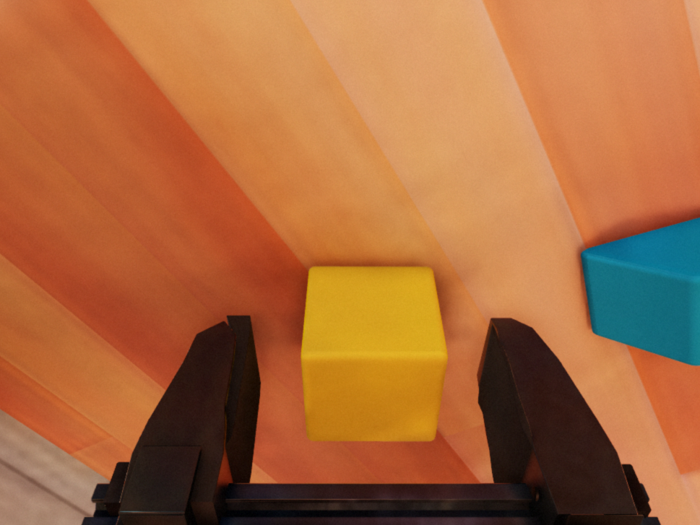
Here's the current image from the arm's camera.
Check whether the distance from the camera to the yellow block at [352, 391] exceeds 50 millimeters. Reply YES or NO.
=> YES
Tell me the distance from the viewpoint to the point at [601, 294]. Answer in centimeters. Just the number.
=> 13.7
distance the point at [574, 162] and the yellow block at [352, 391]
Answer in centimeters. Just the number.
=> 6.7
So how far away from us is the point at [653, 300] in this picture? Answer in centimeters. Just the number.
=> 12.7
